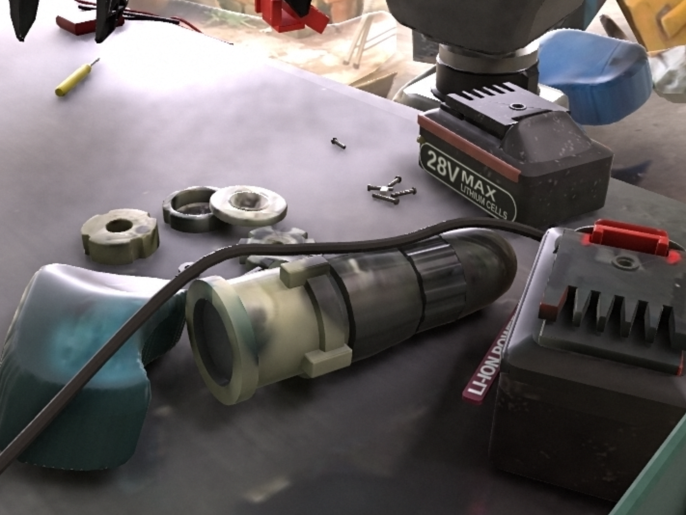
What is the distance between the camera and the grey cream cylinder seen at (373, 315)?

roughly 32.6 cm

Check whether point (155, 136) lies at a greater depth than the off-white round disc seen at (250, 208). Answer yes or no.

yes

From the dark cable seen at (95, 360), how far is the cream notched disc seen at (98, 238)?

roughly 14.2 cm

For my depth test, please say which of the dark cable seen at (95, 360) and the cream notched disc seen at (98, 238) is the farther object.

the cream notched disc

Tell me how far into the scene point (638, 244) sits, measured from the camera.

roughly 31.0 cm

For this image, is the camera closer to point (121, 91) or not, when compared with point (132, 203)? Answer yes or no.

no

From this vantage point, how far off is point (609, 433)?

roughly 27.1 cm

